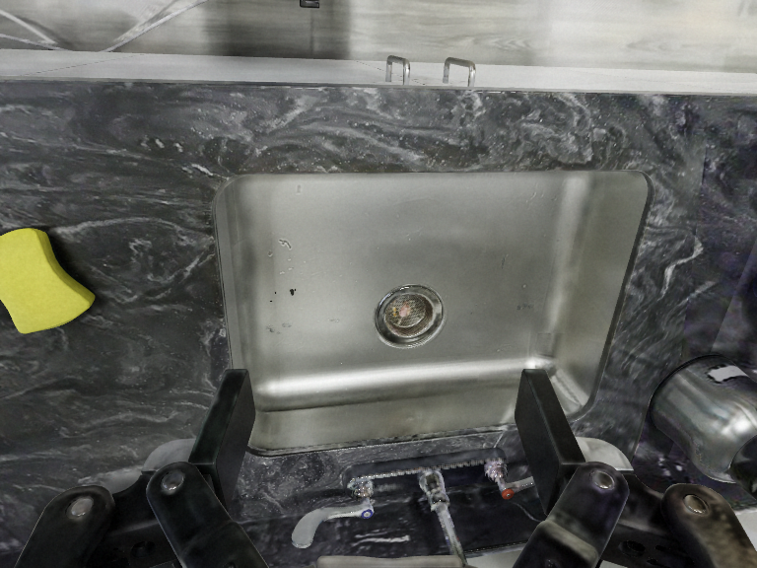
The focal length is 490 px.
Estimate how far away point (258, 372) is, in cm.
77.3
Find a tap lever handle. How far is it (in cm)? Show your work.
Pixel: (303, 540)
Edge pixels: (290, 538), (369, 500)
Size in the image = sqrt((369 - 290)^2 + (538 - 500)^2) = 88 px
Actual size: about 11.8 cm
Distance from the camera = focal length * actual size / size in the image = 490 * 11.8 / 88 = 65.7 cm
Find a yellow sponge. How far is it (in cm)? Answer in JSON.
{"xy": [27, 301], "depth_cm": 48.9}
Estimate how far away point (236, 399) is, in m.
0.141
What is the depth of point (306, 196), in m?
0.668
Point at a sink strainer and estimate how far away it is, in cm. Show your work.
Pixel: (427, 312)
Edge pixels: (375, 315), (441, 315)
Size in the image = 441 - 375 = 66 px
Actual size: about 10.9 cm
Distance from the camera = focal length * actual size / size in the image = 490 * 10.9 / 66 = 80.9 cm
